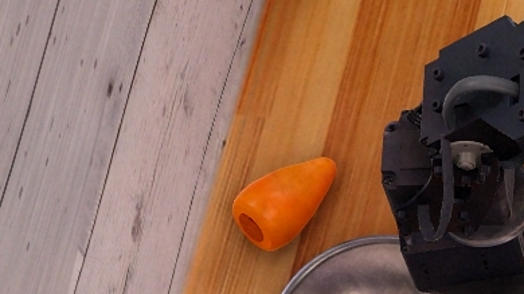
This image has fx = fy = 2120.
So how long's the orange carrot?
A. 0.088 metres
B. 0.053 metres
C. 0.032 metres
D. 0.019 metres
B
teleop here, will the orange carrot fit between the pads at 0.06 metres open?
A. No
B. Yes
B
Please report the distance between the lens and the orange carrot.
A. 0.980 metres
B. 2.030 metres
A
